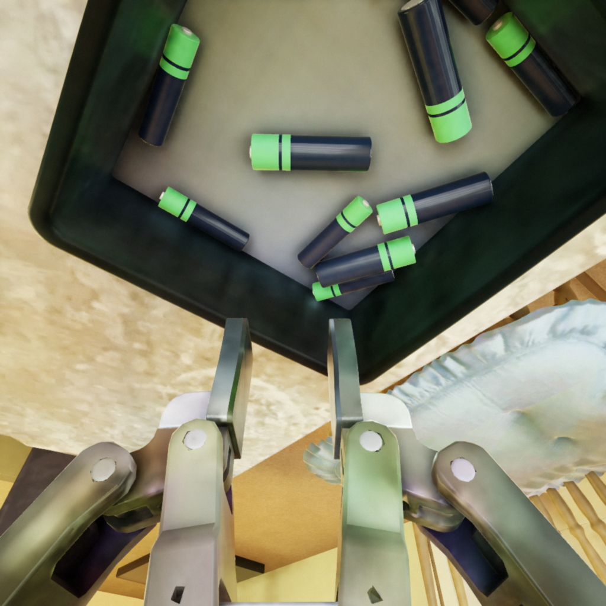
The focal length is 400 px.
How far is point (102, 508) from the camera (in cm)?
8.2
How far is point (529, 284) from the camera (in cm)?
23.4
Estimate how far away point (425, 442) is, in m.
0.556
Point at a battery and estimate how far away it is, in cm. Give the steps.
Position in the image: (325, 149)
Opposite edges: (249, 151), (371, 154)
Size in pixels = √((371 - 249)² + (154 - 151)²) = 122 px
Actual size ≈ 4.9 cm
Depth = focal length · actual size / size in pixels = 400 · 4.9 / 122 = 16.1 cm
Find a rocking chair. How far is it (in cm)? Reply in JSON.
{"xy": [599, 566], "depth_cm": 60.8}
